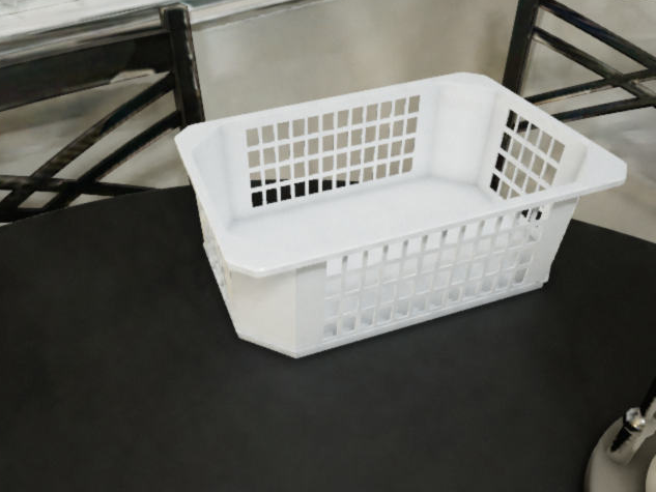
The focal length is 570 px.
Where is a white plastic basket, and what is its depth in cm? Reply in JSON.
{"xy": [269, 273], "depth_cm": 32.9}
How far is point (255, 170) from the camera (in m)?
0.50
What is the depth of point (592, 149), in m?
0.40
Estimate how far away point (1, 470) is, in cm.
34.8
